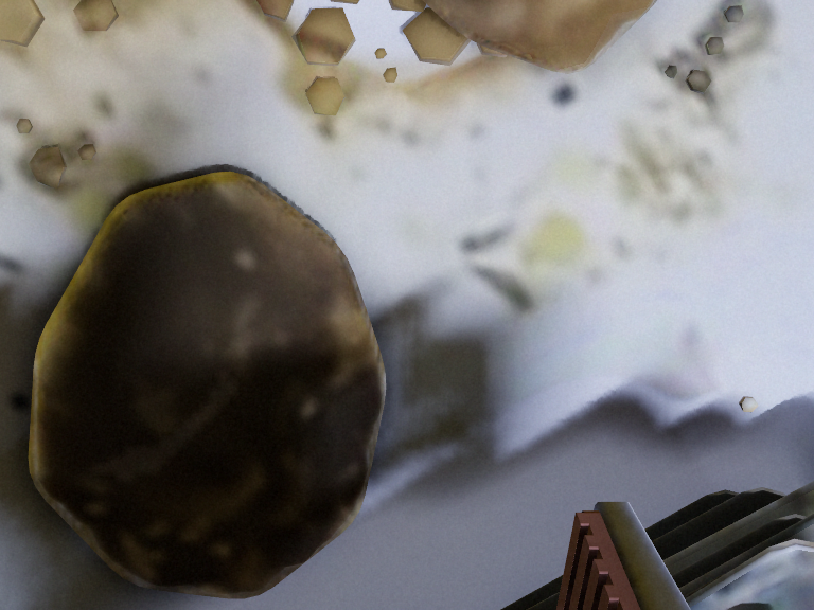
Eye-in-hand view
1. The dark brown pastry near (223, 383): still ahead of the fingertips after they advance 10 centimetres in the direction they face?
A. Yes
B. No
B.
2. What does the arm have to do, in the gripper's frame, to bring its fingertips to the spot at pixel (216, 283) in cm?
1.1 centimetres left, 0.0 centimetres up and 6.4 centimetres forward
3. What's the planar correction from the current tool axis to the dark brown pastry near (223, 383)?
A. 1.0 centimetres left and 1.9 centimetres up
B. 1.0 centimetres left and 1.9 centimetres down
B.
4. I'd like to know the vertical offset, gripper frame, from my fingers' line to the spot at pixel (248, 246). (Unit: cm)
0.7 centimetres up
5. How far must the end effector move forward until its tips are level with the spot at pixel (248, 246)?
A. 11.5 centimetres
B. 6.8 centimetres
B.
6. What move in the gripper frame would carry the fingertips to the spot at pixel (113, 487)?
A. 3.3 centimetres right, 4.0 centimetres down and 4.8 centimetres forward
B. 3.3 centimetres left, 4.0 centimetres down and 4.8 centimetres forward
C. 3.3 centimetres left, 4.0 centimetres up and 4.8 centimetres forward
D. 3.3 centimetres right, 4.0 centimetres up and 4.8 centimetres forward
B.
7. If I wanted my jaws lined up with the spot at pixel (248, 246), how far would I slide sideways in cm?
0.5 centimetres left
